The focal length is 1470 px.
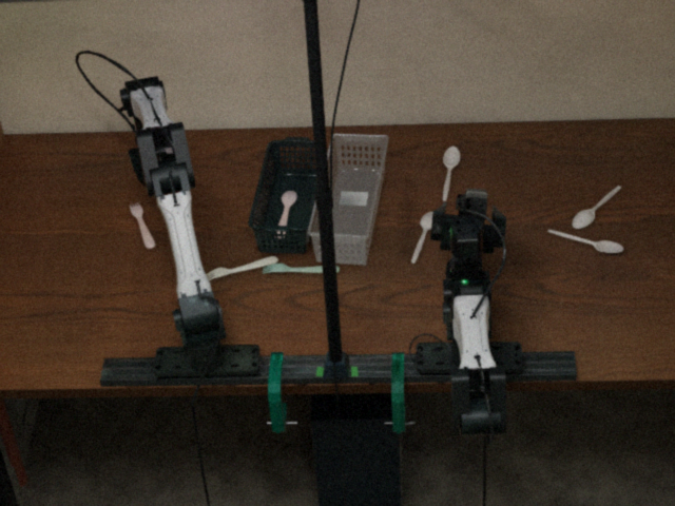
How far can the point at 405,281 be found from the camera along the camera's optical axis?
3.002 m

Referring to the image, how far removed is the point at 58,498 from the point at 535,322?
4.412 feet

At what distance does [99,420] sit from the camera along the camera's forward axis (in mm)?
3754

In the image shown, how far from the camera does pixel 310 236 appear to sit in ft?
10.234

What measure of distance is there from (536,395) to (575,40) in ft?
3.208

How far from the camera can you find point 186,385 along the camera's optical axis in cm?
281.9

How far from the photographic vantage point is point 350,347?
113.16 inches

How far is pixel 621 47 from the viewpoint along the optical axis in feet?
10.598

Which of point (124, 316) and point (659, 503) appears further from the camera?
point (659, 503)

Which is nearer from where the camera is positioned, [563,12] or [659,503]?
[563,12]

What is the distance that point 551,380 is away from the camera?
2780mm

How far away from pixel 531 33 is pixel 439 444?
41.70 inches

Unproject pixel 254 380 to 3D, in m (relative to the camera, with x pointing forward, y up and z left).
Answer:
(2.804, -0.242, 0.158)

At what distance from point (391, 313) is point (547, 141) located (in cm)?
64.4

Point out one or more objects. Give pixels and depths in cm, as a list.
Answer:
- mint green fork (281,268): 303.2 cm
- white spoon (609,249): 303.8 cm
- dark plastic basket (290,182): 324.6 cm
- pale pink fork (148,236): 313.3 cm

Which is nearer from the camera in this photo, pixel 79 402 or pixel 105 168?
pixel 105 168

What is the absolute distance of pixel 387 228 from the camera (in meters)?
3.127

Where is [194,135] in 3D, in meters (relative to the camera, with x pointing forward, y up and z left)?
(3.398, 0.272, 0.330)
